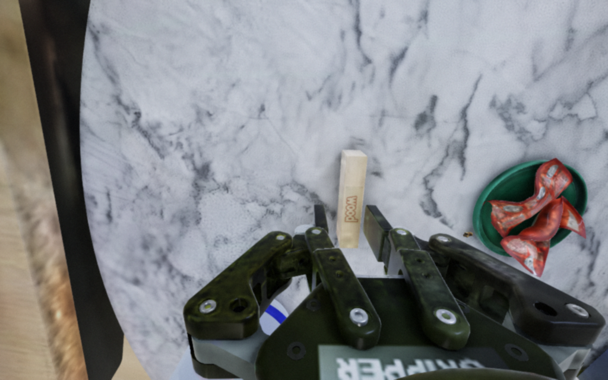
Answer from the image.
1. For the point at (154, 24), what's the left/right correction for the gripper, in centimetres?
13.0cm left.
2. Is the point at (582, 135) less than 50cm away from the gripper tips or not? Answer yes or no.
Yes.
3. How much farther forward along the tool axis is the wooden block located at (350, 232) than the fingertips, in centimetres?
1.0cm.
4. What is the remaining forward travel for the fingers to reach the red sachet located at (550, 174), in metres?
0.024m.
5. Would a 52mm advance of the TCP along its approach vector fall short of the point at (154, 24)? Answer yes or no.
No.
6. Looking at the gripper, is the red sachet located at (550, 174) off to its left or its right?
Right.
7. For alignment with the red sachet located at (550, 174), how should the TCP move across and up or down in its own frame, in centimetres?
16.3cm right, then 2.5cm up.
